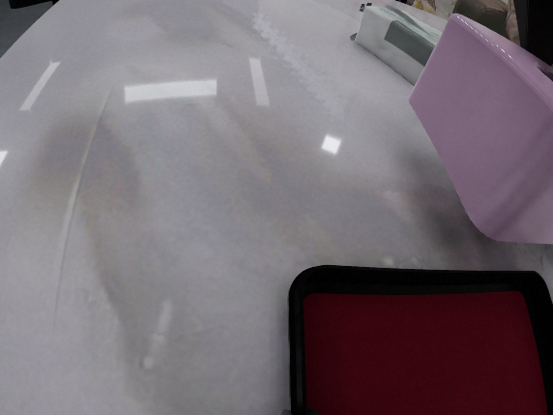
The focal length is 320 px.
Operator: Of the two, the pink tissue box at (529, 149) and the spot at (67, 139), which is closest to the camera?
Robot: pink tissue box at (529, 149)
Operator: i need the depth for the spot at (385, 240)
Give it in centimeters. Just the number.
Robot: 15.8
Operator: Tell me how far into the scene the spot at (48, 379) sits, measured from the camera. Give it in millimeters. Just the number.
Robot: 86
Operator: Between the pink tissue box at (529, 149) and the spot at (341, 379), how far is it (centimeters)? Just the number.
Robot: 11.2
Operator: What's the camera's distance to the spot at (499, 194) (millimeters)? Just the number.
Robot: 103
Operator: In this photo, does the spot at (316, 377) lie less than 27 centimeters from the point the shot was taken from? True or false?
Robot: true
